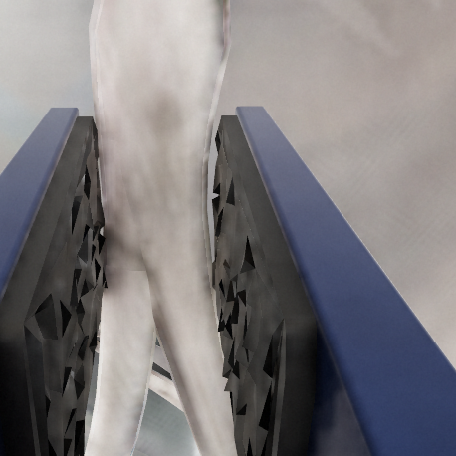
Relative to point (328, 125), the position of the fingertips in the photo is lower.
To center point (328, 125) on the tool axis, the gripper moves 0.042 metres to the right and 0.011 metres down.
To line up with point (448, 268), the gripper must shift right.
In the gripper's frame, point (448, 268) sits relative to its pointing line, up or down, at 0.051 metres down.
